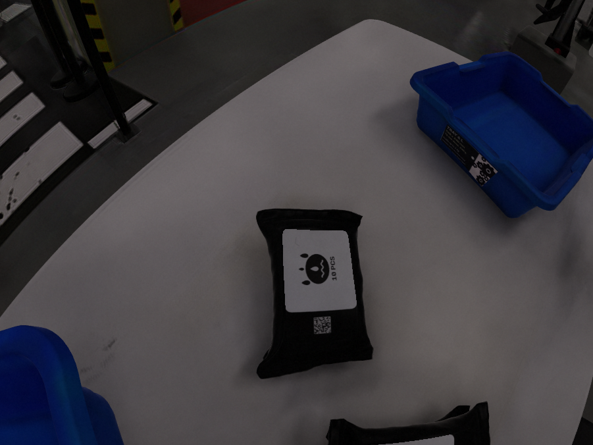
Farther one, the black packet at pixel [329, 255] or the blue bin at pixel [499, 110]?
the blue bin

Find the real distance, not the image one, between pixel [542, 135] and the blue bin at pixel [499, 110].
0.093 m

At what distance from the camera does pixel [337, 128] appear?
0.406 m

